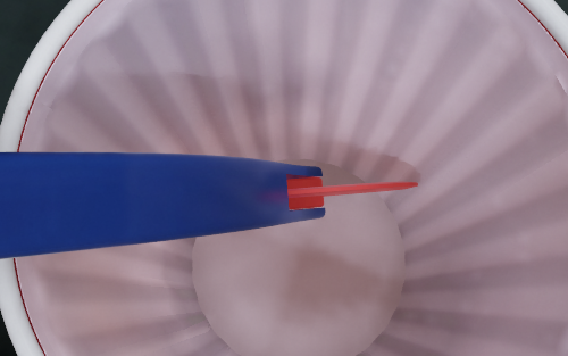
Q: With the blue utensil at 92,201 as zero, what's the depth of point 561,69?
A: Point 561,69 is 0.030 m farther back.
Q: Compute the depth of point 403,101 in camera coordinates.
A: It's 0.186 m away.
Q: Which is farther out, point 218,245 or point 506,251?
A: Point 218,245 is the farther one.
Q: Q: distance between point 262,75 and the blue utensil at 92,201?
A: About 0.089 m.
